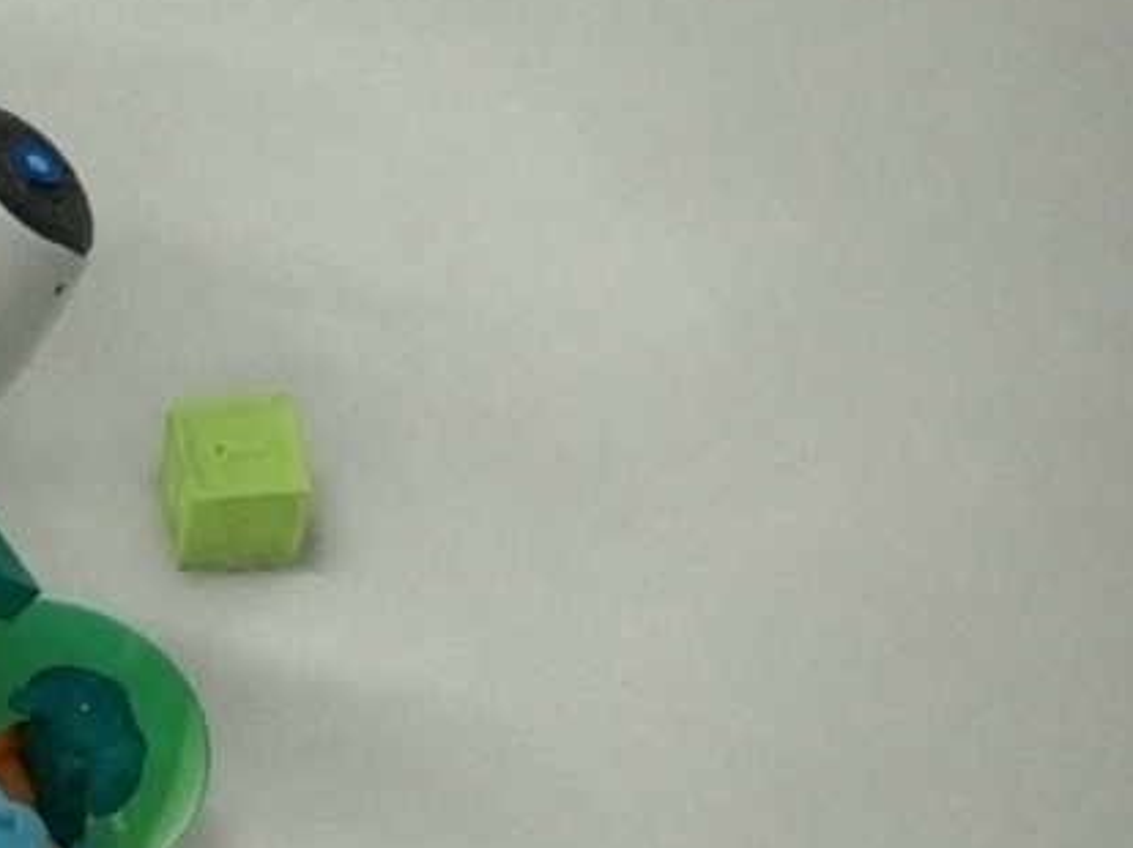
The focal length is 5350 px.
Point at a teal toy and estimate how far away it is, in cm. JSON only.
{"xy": [102, 742], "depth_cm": 221.2}
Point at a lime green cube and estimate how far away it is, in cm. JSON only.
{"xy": [214, 474], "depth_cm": 232.1}
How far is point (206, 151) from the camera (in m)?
2.50
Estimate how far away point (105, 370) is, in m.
2.42
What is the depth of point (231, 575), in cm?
235.5
